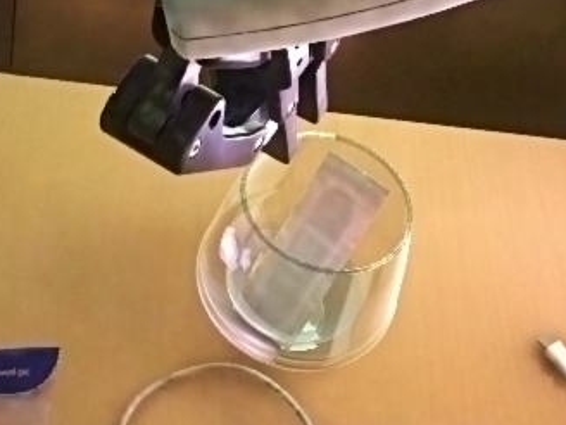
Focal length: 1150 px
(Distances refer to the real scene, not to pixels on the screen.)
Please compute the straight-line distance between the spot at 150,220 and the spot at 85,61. 385 millimeters
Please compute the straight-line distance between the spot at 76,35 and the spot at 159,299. 413 millimeters
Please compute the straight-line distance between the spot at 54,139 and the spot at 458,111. 487 millimeters
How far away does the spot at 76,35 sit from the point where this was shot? 927 millimeters
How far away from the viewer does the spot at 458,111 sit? 1019 millimeters
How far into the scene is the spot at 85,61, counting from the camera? 951 millimeters
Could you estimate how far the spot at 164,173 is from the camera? 623 millimeters
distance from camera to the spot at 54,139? 622 millimeters
